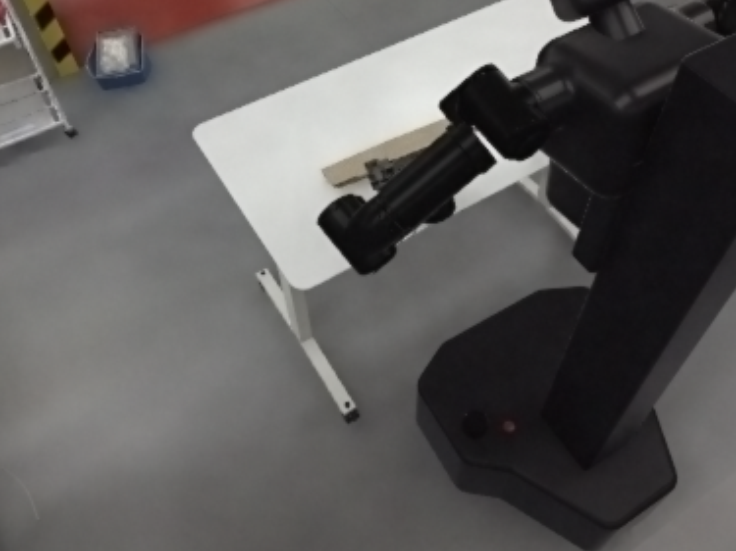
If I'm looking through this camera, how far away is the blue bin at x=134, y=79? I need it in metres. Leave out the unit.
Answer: 3.08
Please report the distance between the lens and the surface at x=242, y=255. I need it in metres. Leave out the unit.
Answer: 2.55
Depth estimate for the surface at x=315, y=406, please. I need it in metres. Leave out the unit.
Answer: 2.20
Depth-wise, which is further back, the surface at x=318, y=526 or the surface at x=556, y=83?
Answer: surface at x=318, y=526
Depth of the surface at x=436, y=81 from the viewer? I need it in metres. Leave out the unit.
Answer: 1.88
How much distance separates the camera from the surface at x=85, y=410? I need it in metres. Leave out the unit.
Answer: 2.23
